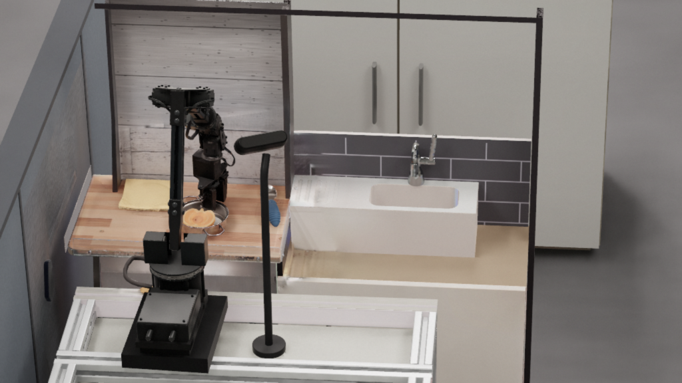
- What is the distance between the camera and the yellow cloth at (x=143, y=197) in m?
- about 4.61 m
- Estimate the distance from the camera to point (x=48, y=54). Answer in m.
- about 4.63 m
- Of point (x=658, y=253) and point (x=510, y=326), which sits deeper in the scene?
- point (x=658, y=253)
- Find the distance between point (x=507, y=334) and the camera. Answer in m.
- about 4.53 m
- Work out how far the yellow cloth at (x=143, y=197) is from point (x=503, y=348). Answer in m.
- about 0.74 m
- Checking: how far is point (x=503, y=348) from my camera right now in m?
- about 4.55 m
